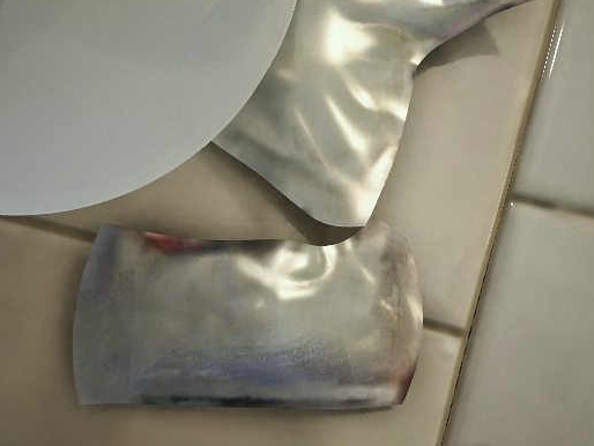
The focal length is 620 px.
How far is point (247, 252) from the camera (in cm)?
12.0
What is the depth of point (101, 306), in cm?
12.0
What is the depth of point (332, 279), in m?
0.119
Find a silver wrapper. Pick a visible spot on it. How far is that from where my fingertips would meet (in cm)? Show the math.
Where the fingertips would meet: pixel (255, 413), depth ≈ 8.7 cm
Silver wrapper: pixel (173, 300), depth ≈ 11.9 cm
Ahead = object depth − fingertip depth = 11.9 − 8.7 = 3.2 cm
Right of the fingertips ≈ -1.6 cm
Down from the fingertips ≈ -1.1 cm
Total distance = √(ahead² + right² + down²) = √(3.2² + (-1.6)² + (-1.1)²) = 3.7 cm
